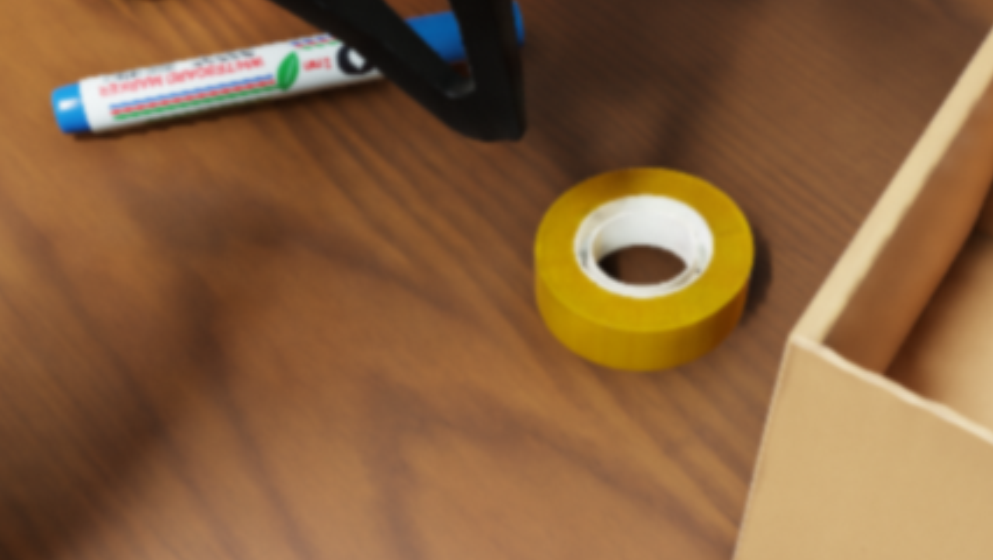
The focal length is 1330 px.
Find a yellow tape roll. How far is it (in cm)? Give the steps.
Position in the image: (618, 218)
Edges: (536, 269), (749, 269)
Apparent size = 749 − 536 = 213 px
True size ≈ 5.4 cm
Depth = focal length × true size ÷ apparent size = 1330 × 5.4 ÷ 213 = 33.7 cm
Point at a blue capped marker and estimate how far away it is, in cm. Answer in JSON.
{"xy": [187, 78], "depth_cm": 38.4}
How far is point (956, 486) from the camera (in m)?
0.226
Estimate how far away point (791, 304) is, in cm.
35.2
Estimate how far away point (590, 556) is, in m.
0.317
